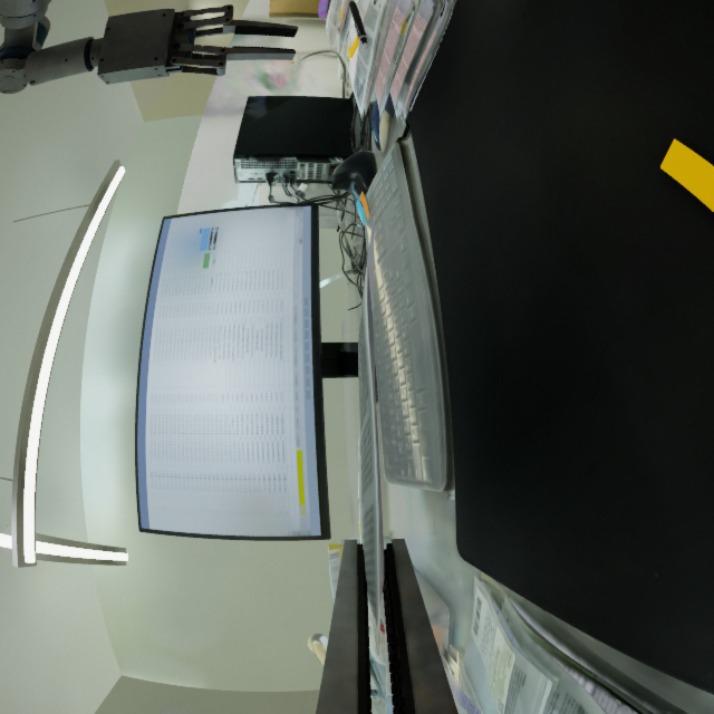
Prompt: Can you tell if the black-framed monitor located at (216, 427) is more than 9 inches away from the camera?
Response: Yes

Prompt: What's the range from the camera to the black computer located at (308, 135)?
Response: Around 29.3 inches.

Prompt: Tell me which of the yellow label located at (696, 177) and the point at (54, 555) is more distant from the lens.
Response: The point at (54, 555) is further away.

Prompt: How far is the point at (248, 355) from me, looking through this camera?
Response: Estimated at 22.0 inches.

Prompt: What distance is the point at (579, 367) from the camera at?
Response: About 6.3 inches from the camera.

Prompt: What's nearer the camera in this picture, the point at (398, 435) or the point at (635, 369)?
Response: Looks like the point at (635, 369).

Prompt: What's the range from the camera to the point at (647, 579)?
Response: About 3.8 inches from the camera.

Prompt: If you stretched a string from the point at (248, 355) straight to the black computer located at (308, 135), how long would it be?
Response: Just about 22.4 inches.

